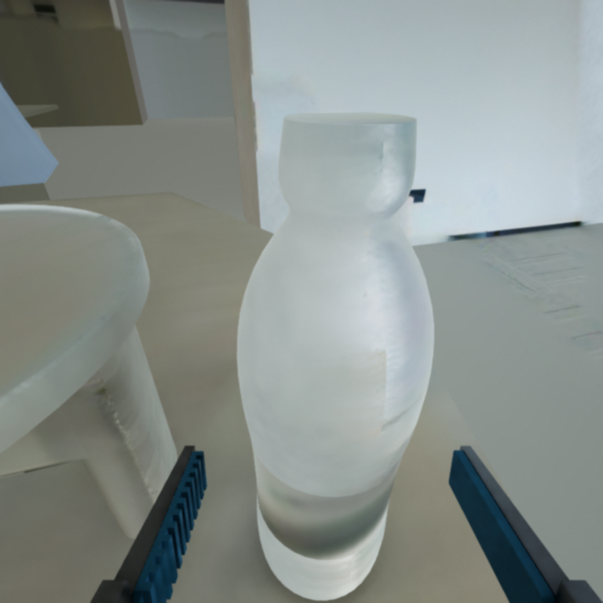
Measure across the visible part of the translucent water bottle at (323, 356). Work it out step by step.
Real size ≈ 5.4 cm
Edge pixels: (237, 356), (432, 356)
Size in the image = 432 − 237 = 195 px
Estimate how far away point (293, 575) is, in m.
0.148
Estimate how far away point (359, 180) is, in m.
0.069
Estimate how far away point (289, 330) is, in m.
0.082
